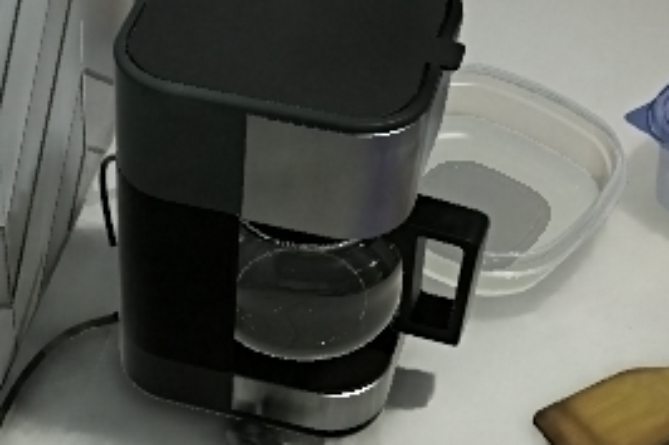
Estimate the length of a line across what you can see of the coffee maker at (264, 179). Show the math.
Real size ≈ 16.4 cm
Opposite edges: (115, 149), (412, 210)
Size in the image = √((412 − 115)² + (210 − 149)²) = 303 px
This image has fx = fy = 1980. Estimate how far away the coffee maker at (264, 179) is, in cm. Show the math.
Distance from the camera = focal length × real size ÷ size in the image = 1980 × 16.4 ÷ 303 = 107.2 cm
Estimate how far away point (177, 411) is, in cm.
121.8
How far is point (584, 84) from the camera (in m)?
1.39
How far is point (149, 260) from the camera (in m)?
1.13
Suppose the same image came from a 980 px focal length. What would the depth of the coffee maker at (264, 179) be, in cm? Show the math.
Distance from the camera = focal length × real size ÷ size in the image = 980 × 16.4 ÷ 303 = 53.0 cm
